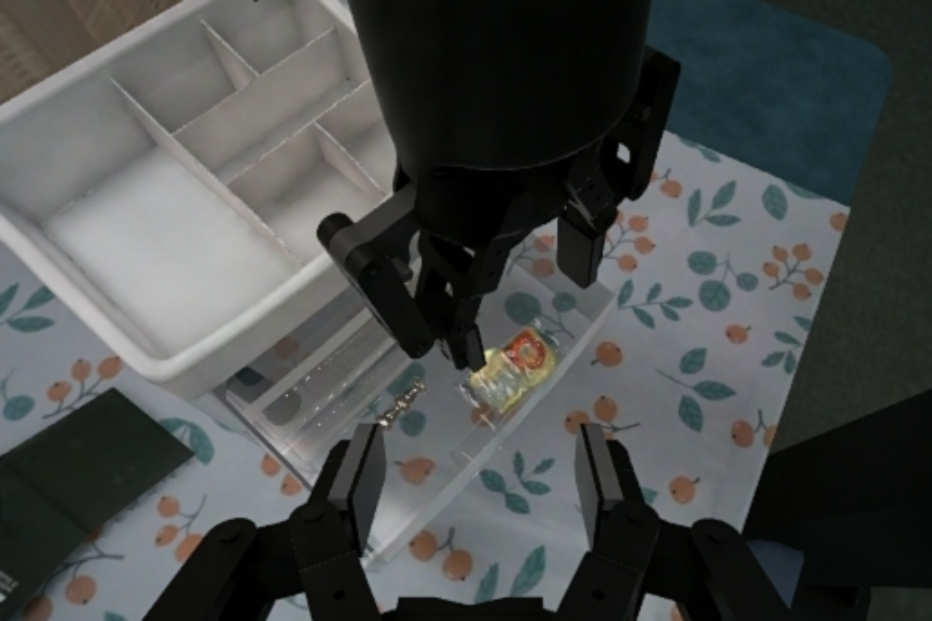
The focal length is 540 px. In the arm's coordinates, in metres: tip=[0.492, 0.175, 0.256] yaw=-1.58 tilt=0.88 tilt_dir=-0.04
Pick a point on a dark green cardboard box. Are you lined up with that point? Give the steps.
Dark green cardboard box: at (75, 486)
Spot straight below the gripper: (476, 524)
Offset right in the image ≈ -0.321 m
Offset up in the image ≈ 0.026 m
Image right, in the arm's axes = (cos(yaw), sin(yaw)) = (cos(-1.58), sin(-1.58)) = (-0.009, -1.000)
Image up, in the arm's axes = (-sin(yaw), cos(yaw)) = (1.000, -0.009)
Move = offset right × image right + offset up × image up = -0.321 × (-0.009, -1.000) + 0.026 × (1.000, -0.009) = (0.029, 0.321) m
New position = tip + move = (0.492, 0.175) + (0.029, 0.321) = (0.521, 0.496) m
Length of the move = √(0.029² + 0.321²) = 0.322 m
Lined up (within 0.02 m)? 0.322 ≥ 0.02, so no
